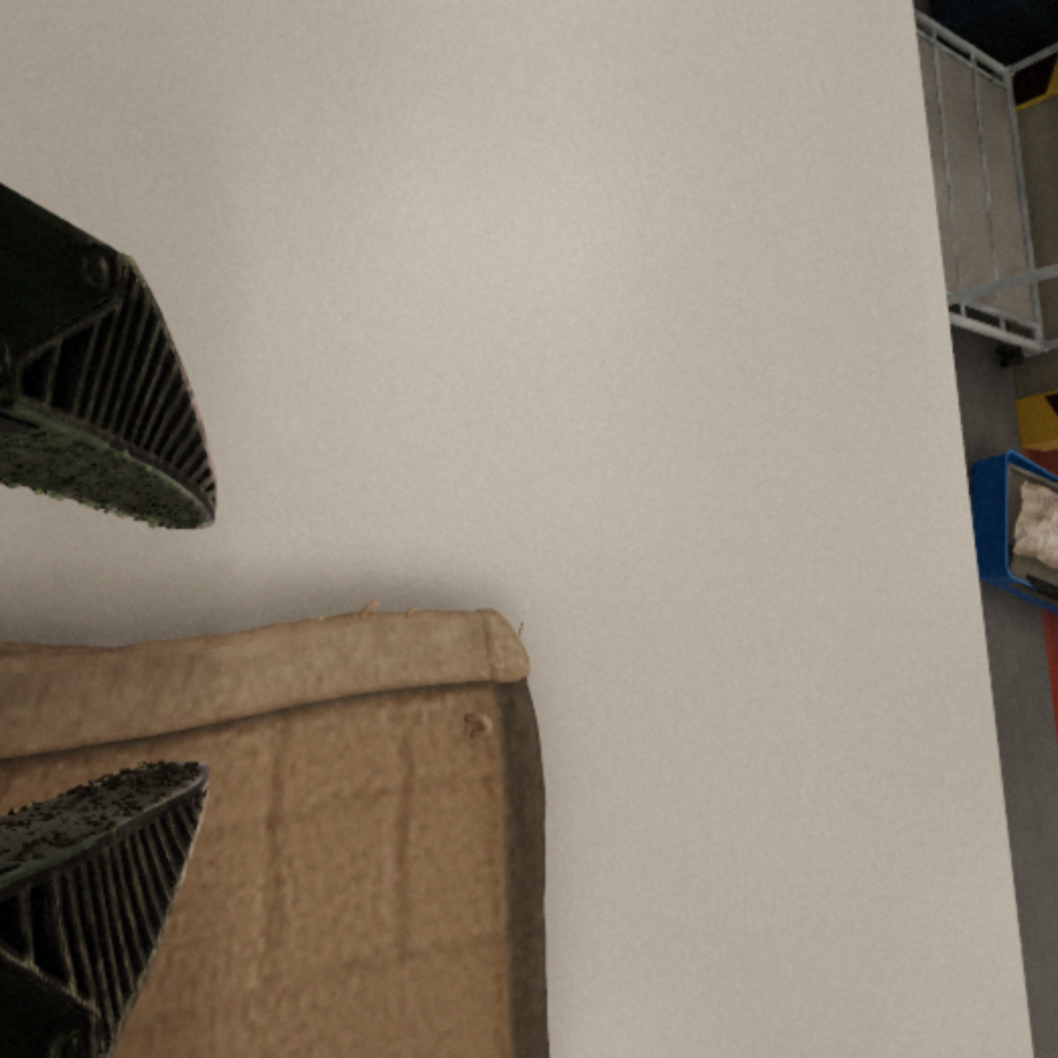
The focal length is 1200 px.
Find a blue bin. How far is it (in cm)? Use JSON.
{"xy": [1028, 523], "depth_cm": 193.9}
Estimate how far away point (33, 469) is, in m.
0.163
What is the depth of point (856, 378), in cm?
43.0
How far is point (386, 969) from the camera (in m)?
0.256
